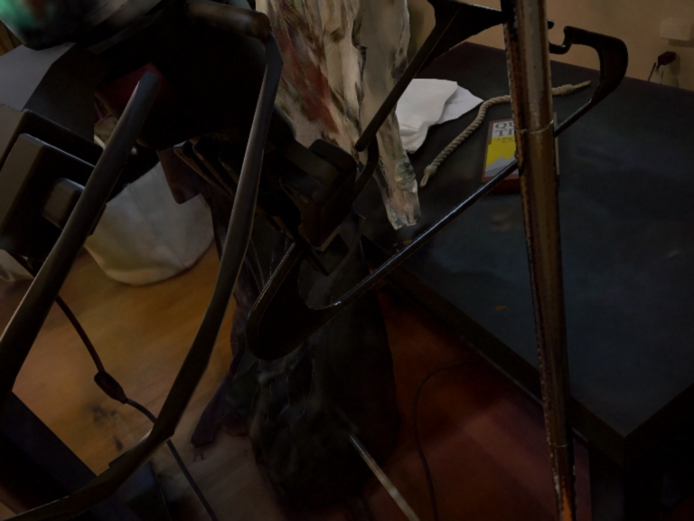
Operator: need distance the metallic clothes rack at pixel (534,52) to the beige cord at pixel (442,156)
A rough figure will do.
Robot: The distance separating the metallic clothes rack at pixel (534,52) and the beige cord at pixel (442,156) is roughly 61 cm.
Operator: What depth would a depth sensor at the camera report for the metallic clothes rack at pixel (534,52)? A rough figure will do.
Robot: The metallic clothes rack at pixel (534,52) sits 35 cm from the camera.
Operator: Estimate the true distance between the black coat hanger at pixel (282,308) and the point at (689,211). A rough figure will do.
Robot: Straight-line distance, the black coat hanger at pixel (282,308) to the point at (689,211): 59 cm.
Operator: need distance the point at (400,370) to the point at (618,239)
A rough figure will do.
Robot: Straight-line distance, the point at (400,370) to the point at (618,239): 63 cm.
